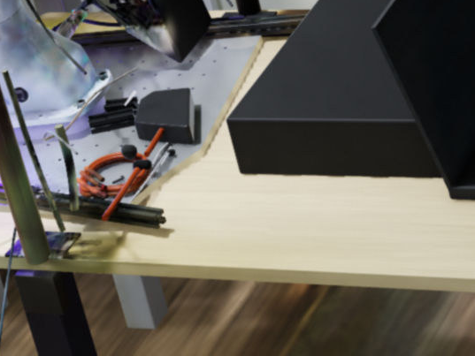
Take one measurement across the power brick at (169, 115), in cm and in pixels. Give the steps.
Real span ≈ 8.1 cm
Edges: (136, 114), (194, 116)
Apparent span = √((194 - 136)² + (116 - 114)²) = 58 px
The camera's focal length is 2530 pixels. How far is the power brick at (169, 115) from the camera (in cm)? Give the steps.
Depth = focal length × real span / apparent span = 2530 × 8.1 / 58 = 353.3 cm
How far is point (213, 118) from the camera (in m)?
3.538
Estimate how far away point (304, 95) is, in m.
3.369
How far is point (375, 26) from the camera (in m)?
3.136
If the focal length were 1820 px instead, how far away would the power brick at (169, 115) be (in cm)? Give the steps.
Depth = focal length × real span / apparent span = 1820 × 8.1 / 58 = 254.2 cm
